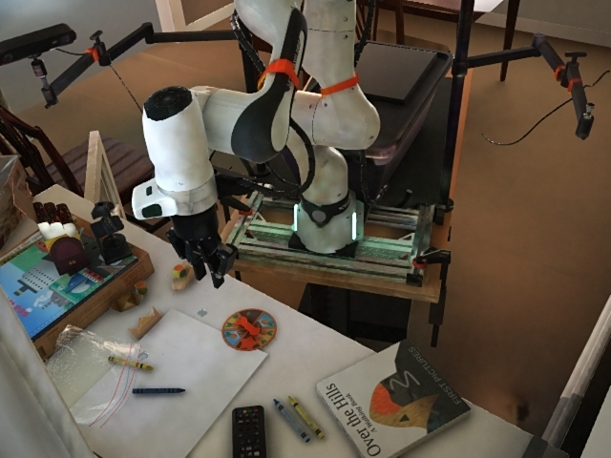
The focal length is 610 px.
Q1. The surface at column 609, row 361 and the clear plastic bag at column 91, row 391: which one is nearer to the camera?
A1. the clear plastic bag at column 91, row 391

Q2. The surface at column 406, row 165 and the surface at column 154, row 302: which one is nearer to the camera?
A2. the surface at column 154, row 302

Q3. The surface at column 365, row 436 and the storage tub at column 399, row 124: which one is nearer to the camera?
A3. the surface at column 365, row 436

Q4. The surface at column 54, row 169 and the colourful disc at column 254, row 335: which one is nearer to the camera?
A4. the colourful disc at column 254, row 335

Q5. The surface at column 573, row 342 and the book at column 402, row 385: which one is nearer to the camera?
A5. the book at column 402, row 385

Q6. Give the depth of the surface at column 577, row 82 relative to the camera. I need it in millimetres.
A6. 1195 mm

